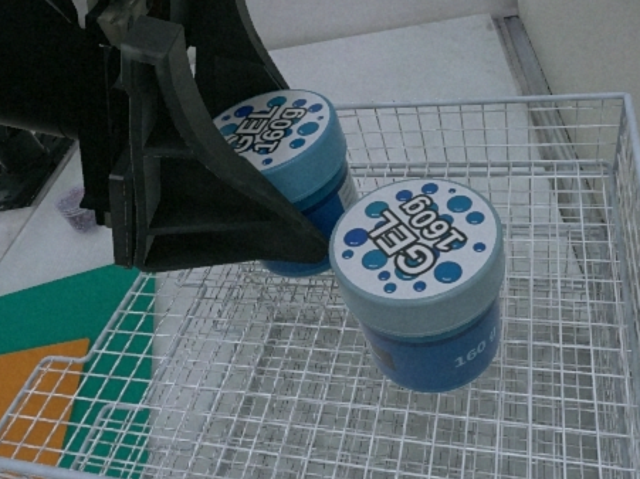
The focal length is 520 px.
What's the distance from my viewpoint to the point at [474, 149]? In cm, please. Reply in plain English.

The camera sees the point at [474, 149] at a depth of 65.0 cm.

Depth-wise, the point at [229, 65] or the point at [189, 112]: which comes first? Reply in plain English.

Of the point at [229, 65] and the point at [189, 112], the lower depth value goes to the point at [189, 112].

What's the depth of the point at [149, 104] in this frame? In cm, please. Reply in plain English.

From the look of it, the point at [149, 104] is 17.7 cm from the camera.

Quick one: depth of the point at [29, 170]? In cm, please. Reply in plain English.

Measured from the camera, the point at [29, 170] is 86.0 cm away.

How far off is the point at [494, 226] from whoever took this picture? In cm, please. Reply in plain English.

From the viewpoint of this photo, the point at [494, 226] is 18.7 cm away.

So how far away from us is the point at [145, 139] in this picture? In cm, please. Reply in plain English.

The distance from the camera to the point at [145, 139] is 18.1 cm.

